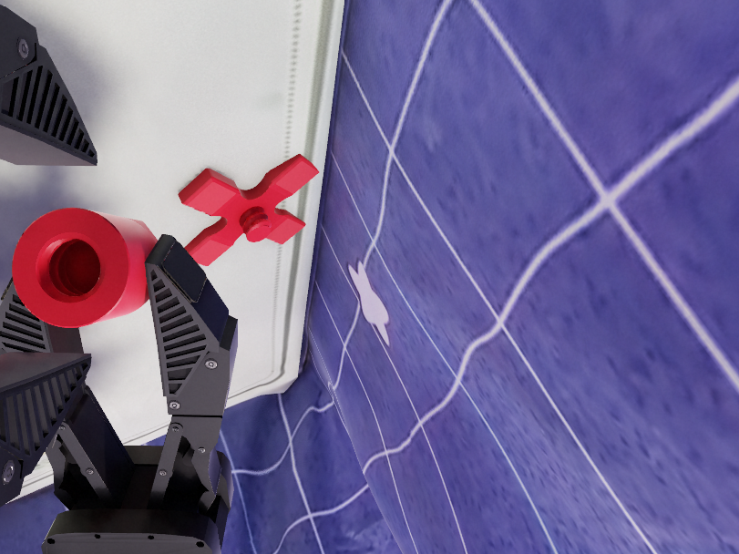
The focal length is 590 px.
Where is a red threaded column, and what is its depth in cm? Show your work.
Location: (56, 284)
Endpoints: (73, 327), (90, 210)
Apparent size = sqrt((90 - 73)^2 + (327 - 210)^2) = 118 px
Real size: about 4.2 cm
Distance = focal length * real size / apparent size = 590 * 4.2 / 118 = 21.0 cm
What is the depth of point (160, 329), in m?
0.235
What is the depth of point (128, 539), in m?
0.266
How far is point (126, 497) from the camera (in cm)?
28.5
